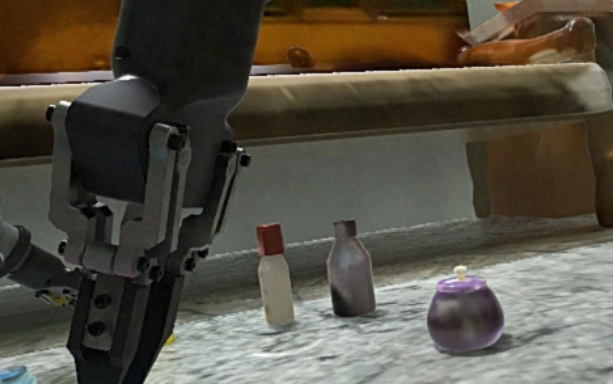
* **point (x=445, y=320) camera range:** 24.8in
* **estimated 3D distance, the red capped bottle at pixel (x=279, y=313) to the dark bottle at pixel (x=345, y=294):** 4.1in
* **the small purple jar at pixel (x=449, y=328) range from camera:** 24.6in
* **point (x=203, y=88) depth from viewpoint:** 9.1in
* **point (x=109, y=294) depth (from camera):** 9.1in
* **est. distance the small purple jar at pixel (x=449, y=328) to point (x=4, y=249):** 20.3in
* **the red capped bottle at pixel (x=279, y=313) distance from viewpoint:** 35.4in
